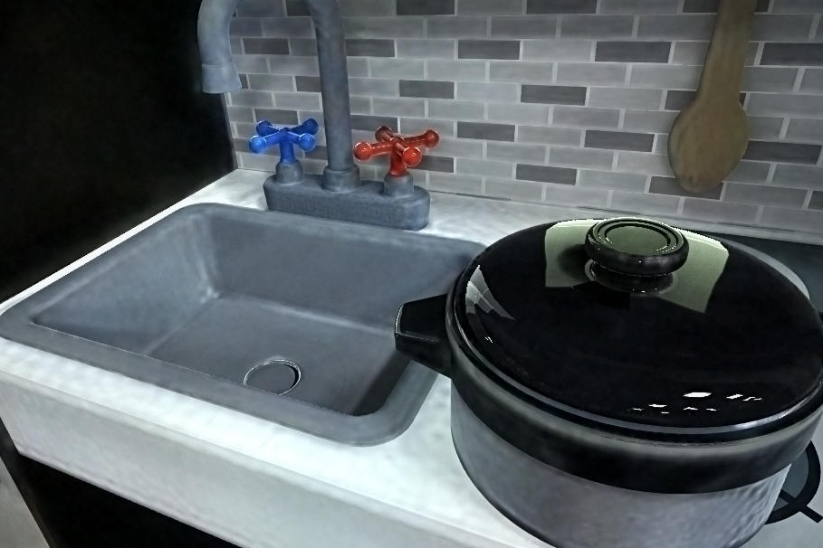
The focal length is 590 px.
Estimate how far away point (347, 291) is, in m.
0.425
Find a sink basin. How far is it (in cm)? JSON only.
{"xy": [328, 288], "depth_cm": 43.1}
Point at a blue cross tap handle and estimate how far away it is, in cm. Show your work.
Position in the image: (287, 136)
Edges: (249, 142), (315, 139)
Size in pixels = sqrt((315 - 249)**2 + (142 - 139)**2) = 66 px
Physical size ~ 4.6 cm
Distance from the camera = focal length * physical size / size in pixels = 590 * 4.6 / 66 = 41.1 cm
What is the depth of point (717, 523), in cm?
17.3
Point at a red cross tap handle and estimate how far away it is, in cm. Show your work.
Position in the image: (399, 151)
Edges: (393, 174), (396, 136)
Size in pixels = sqrt((396 - 393)**2 + (174 - 136)**2) = 38 px
Physical size ~ 2.5 cm
Distance from the camera = focal length * physical size / size in pixels = 590 * 2.5 / 38 = 38.8 cm
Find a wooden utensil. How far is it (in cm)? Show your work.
Position in the image: (693, 154)
Edges: (689, 190), (755, 11)
Size in pixels = sqrt((755 - 689)**2 + (190 - 11)**2) = 191 px
Physical size ~ 10.7 cm
Distance from the camera = focal length * physical size / size in pixels = 590 * 10.7 / 191 = 33.1 cm
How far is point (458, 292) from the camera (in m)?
0.209
